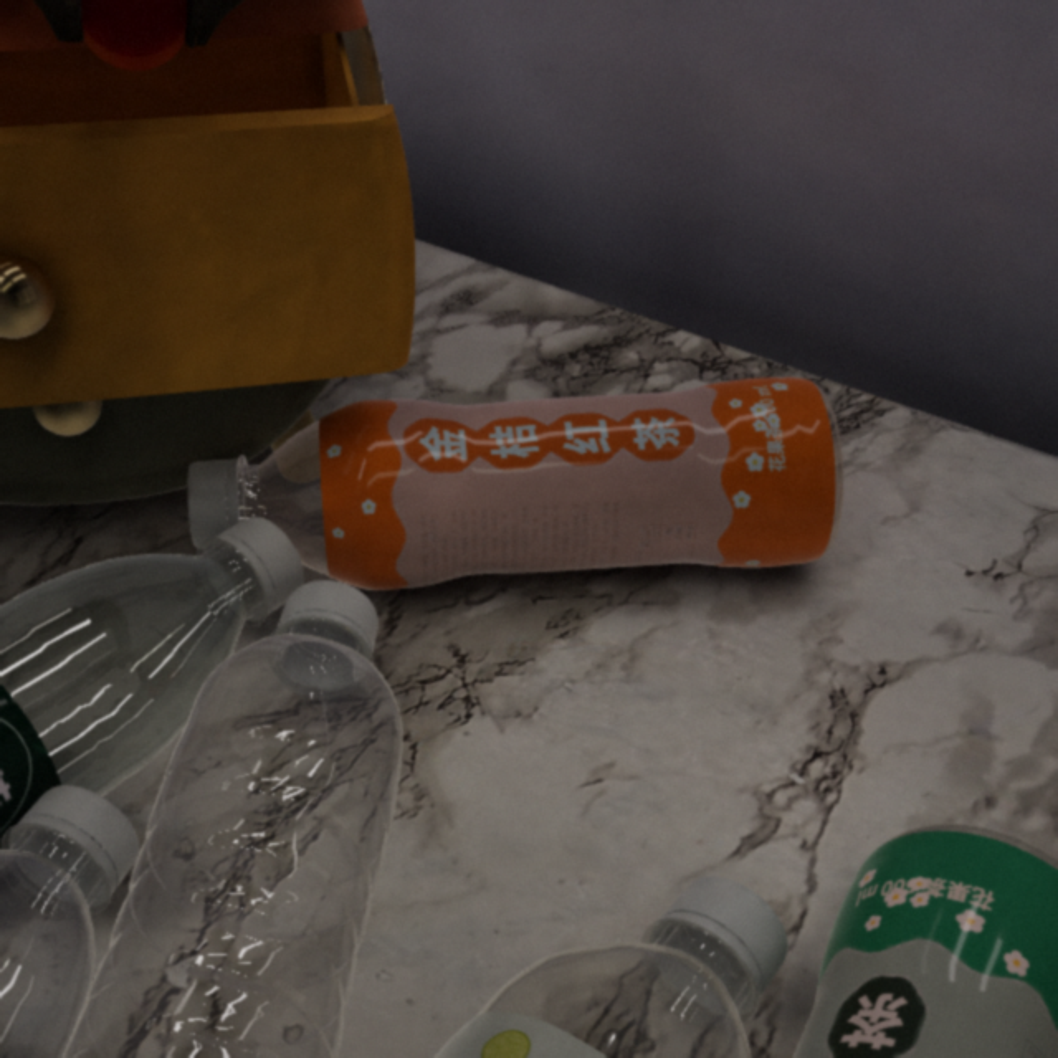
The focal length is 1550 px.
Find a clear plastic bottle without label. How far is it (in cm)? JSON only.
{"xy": [262, 891], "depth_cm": 36.5}
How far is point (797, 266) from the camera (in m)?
0.710
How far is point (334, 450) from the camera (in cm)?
50.8
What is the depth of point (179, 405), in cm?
54.9
